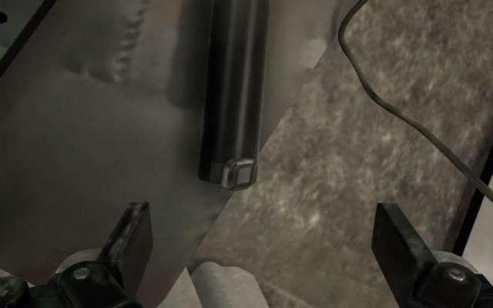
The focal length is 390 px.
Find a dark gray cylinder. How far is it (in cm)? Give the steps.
Position in the image: (235, 103)
Edge pixels: (204, 92), (263, 96)
Size in the image = sqrt((263 - 204)^2 + (96 - 92)^2) = 59 px
Real size: about 3.8 cm
Depth = focal length * real size / size in the image = 390 * 3.8 / 59 = 25.1 cm
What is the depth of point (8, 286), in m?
0.10
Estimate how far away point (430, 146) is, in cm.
127.8
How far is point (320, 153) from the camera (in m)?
1.17
